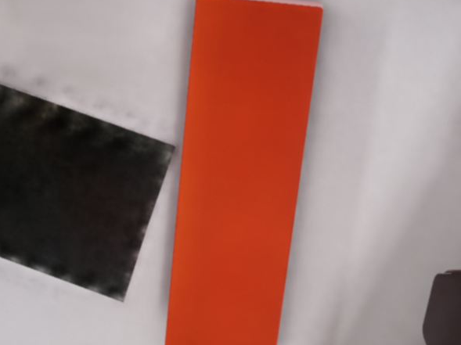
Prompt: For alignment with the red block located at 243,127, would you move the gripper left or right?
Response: right

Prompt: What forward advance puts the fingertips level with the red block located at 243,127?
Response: 6.3 centimetres

